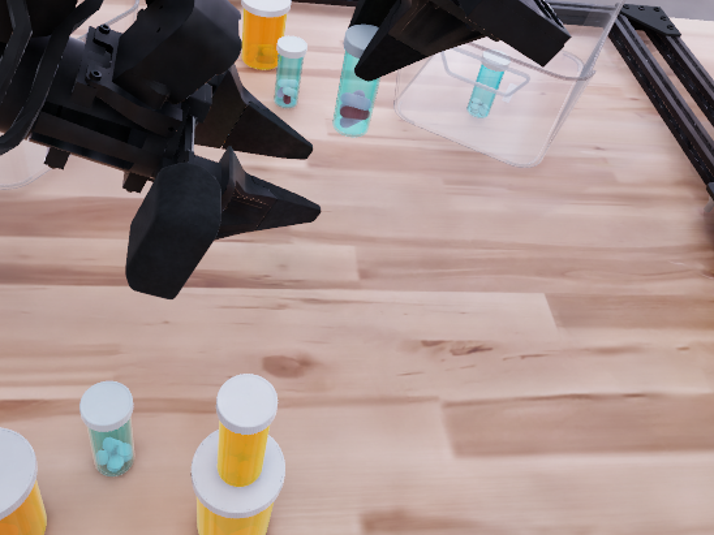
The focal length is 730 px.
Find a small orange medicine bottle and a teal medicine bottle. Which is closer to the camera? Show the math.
Small orange medicine bottle: at (235, 448), depth: about 32.1 cm
Teal medicine bottle: at (348, 113), depth: about 42.0 cm
Comparison: 32.1 < 42.0
Closer to the camera: small orange medicine bottle
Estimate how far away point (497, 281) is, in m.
0.560
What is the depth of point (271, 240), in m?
0.556
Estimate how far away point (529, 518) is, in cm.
43.0
